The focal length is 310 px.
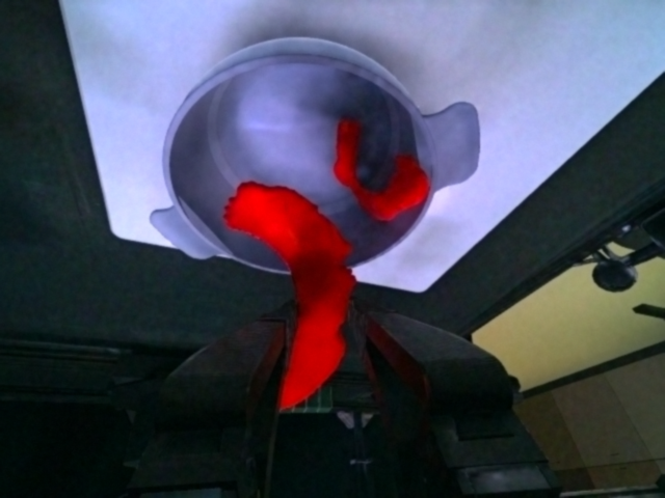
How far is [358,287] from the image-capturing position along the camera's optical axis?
0.315m

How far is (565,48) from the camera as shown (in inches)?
5.88

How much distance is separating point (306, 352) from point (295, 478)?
0.553 metres

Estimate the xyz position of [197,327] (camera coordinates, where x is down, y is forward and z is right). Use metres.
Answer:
(0.092, 0.366, -0.158)

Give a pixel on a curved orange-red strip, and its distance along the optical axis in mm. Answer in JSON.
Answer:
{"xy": [255, 208], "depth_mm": 128}

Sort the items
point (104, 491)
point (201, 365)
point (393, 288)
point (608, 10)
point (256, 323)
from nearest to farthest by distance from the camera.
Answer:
point (201, 365)
point (256, 323)
point (608, 10)
point (393, 288)
point (104, 491)

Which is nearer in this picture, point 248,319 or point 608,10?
point 608,10

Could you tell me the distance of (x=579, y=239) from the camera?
27.1cm

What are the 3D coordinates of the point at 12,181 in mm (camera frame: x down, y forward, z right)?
(-43, 198, -204)

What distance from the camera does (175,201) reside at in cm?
14.0

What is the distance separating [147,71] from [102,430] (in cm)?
61.0

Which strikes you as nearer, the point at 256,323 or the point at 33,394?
the point at 256,323

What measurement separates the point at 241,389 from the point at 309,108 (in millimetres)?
141

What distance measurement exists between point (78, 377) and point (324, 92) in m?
0.575

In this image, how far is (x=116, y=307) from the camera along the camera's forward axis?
323 millimetres

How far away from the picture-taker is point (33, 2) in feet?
0.429

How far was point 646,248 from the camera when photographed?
0.250m

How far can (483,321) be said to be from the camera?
0.389m
